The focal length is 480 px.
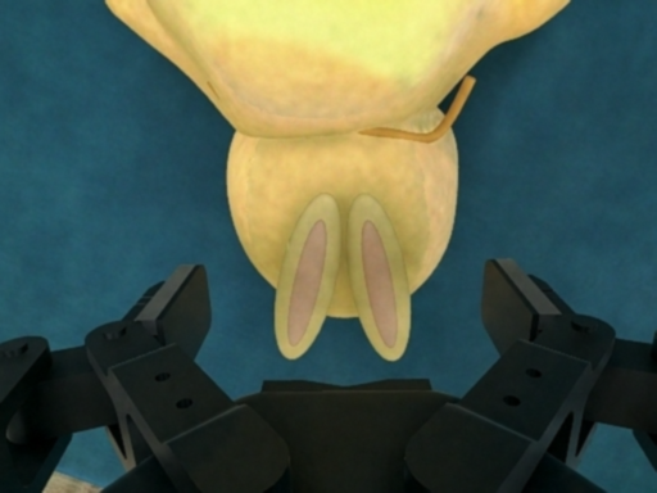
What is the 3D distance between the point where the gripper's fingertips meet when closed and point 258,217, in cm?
3.5

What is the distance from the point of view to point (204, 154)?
225 millimetres

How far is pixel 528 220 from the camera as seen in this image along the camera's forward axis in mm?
232

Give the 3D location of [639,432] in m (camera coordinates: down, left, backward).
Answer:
(0.039, -0.066, -0.101)

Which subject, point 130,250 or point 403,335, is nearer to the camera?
point 403,335

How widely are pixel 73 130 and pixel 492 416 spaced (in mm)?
223

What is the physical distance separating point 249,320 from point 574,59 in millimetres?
197

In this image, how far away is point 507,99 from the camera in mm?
213

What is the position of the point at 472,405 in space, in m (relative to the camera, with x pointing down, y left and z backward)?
(0.024, -0.022, -0.071)

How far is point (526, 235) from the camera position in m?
0.235

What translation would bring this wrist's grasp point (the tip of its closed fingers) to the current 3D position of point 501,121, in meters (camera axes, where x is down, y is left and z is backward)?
(-0.068, -0.073, -0.063)

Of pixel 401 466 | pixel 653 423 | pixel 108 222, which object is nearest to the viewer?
pixel 401 466

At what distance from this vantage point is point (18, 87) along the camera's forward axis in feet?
0.710

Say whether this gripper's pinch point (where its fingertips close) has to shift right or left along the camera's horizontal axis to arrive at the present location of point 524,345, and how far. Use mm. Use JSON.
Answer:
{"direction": "right", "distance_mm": 30}

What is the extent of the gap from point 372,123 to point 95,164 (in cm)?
15.0

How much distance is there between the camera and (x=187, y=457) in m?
0.060

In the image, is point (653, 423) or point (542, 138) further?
point (542, 138)

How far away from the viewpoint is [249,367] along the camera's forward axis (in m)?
0.265

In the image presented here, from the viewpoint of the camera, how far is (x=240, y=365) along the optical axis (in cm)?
26.4

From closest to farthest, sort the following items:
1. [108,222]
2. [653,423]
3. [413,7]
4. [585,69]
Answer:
[653,423], [413,7], [585,69], [108,222]

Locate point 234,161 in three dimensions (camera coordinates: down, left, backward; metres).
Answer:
(-0.029, 0.032, -0.164)

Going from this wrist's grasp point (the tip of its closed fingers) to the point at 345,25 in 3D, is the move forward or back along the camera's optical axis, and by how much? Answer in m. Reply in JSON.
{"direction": "back", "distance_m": 0.037}

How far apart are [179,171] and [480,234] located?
149mm

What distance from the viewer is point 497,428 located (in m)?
0.064

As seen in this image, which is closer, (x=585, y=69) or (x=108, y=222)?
(x=585, y=69)

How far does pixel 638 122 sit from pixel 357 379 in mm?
186

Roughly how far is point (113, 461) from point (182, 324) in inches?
8.57
